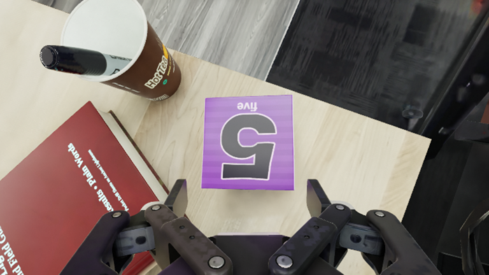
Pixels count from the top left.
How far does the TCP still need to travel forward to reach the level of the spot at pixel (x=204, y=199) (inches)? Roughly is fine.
Approximately 4 inches.
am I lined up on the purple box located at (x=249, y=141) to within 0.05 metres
Yes
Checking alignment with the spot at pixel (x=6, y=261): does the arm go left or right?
That's left.
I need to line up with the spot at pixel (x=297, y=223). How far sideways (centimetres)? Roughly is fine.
My estimate is 6 centimetres right.
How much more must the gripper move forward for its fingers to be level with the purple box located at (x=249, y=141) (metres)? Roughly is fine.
Approx. 0.03 metres.
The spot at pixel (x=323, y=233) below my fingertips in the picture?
Yes.
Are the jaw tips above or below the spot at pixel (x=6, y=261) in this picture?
The jaw tips appear above the spot at pixel (x=6, y=261) in the picture.
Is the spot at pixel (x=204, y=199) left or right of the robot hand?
That's left.
